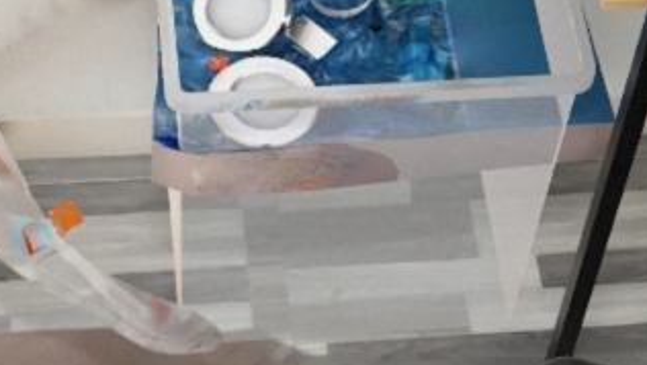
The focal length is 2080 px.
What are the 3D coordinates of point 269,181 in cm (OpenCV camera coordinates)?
(-6.3, -0.1, 240.9)

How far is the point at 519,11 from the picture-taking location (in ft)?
8.287

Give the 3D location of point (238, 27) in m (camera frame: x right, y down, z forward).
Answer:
(-0.101, -0.183, 2.467)

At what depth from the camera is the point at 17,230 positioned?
2432 millimetres

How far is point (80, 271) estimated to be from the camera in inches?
95.49

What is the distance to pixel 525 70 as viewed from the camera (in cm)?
247.1

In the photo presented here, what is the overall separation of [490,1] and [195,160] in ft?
1.423

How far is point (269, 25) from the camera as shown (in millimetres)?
2466

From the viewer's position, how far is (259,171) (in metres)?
2.393

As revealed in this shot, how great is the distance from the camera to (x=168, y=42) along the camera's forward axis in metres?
2.306

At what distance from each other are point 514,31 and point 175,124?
43.3 centimetres

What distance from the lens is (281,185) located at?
7.934 feet

